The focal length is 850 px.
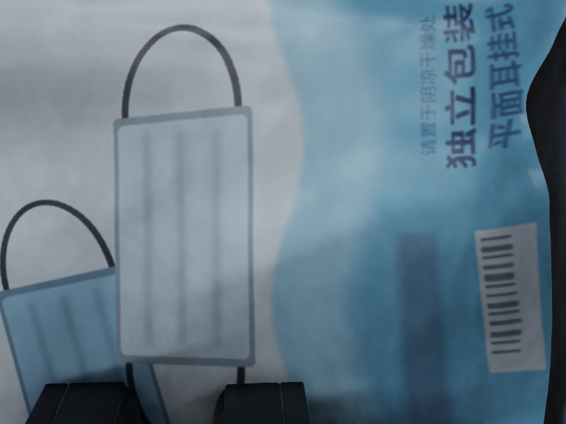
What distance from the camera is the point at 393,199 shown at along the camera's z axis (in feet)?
0.517

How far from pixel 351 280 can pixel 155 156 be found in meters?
0.043

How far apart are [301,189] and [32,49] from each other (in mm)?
54

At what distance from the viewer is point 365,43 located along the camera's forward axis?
15.1 cm

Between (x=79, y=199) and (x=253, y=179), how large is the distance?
0.032 m

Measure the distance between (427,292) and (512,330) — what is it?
0.019 m

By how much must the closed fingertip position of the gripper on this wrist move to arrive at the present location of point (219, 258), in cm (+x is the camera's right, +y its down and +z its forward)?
(0.9, -3.3, -1.3)

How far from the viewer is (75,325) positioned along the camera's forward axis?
0.161 meters

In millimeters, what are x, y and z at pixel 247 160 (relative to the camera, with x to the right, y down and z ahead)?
(-6, -9, 155)

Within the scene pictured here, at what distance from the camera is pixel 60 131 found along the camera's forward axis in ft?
0.499

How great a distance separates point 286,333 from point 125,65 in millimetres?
58

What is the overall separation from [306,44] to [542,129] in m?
0.064

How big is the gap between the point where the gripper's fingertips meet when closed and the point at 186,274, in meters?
0.032

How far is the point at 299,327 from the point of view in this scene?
0.162m

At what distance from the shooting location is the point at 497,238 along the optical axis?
0.159m

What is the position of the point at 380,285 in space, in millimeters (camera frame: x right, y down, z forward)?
(18, 14, 161)

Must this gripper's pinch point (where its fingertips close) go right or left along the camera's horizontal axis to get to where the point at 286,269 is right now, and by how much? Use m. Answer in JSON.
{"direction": "right", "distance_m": 0.021}

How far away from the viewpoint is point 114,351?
162mm

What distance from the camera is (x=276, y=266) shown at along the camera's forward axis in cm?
15.9

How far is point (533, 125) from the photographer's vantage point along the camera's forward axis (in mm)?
192

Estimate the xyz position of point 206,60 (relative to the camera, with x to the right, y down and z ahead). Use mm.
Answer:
(-13, -27, 151)
